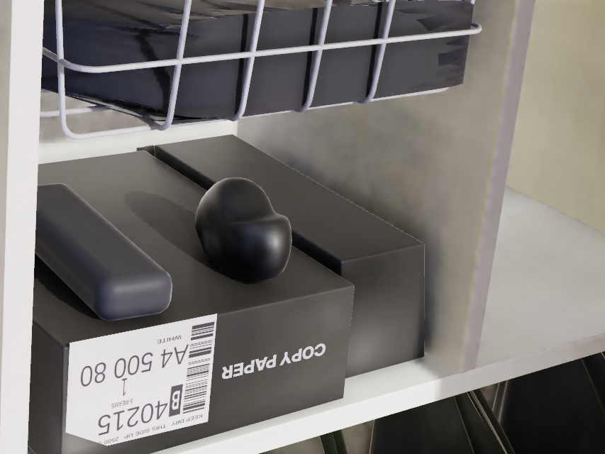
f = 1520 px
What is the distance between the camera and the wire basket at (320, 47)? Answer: Around 92.5 centimeters
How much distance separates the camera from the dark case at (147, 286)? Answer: Around 94.6 centimeters
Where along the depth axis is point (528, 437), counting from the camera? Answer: Around 156.2 centimeters
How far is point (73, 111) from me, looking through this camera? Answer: Around 90.8 centimeters
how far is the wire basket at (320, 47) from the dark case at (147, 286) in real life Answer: Around 18.3 centimeters
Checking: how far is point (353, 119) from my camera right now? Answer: Around 118.3 centimeters
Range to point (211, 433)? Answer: Around 100.8 centimeters
